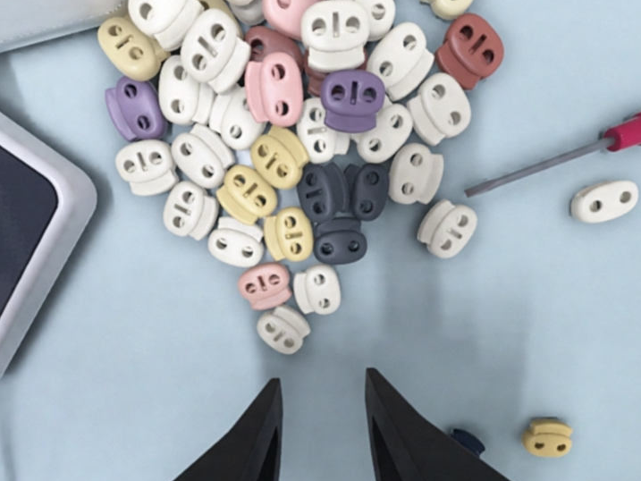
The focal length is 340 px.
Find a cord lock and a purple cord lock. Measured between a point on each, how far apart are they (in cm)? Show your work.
Cord lock: pixel (265, 292), depth ≈ 12.7 cm
Purple cord lock: pixel (145, 103), depth ≈ 10.8 cm
Difference in the image plane ≈ 7.0 cm
Depth difference = 12.7 - 10.8 = 1.9 cm
Total distance = √(difference in the image plane² + depth difference²) = √(7.0² + 1.9²) = 7.3 cm
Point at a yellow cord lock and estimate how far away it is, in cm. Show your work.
Position in the image: (293, 162)
Edges: (259, 136), (300, 177)
Size in the image = √((300 - 259)² + (177 - 136)²) = 58 px
Real size ≈ 1.9 cm
Distance = focal length · real size / size in the image = 340 · 1.9 / 58 = 11.1 cm
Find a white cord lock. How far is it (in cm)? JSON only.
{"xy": [192, 210], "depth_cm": 11.8}
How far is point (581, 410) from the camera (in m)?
0.147
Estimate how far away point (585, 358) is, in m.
0.140
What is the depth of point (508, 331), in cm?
13.7
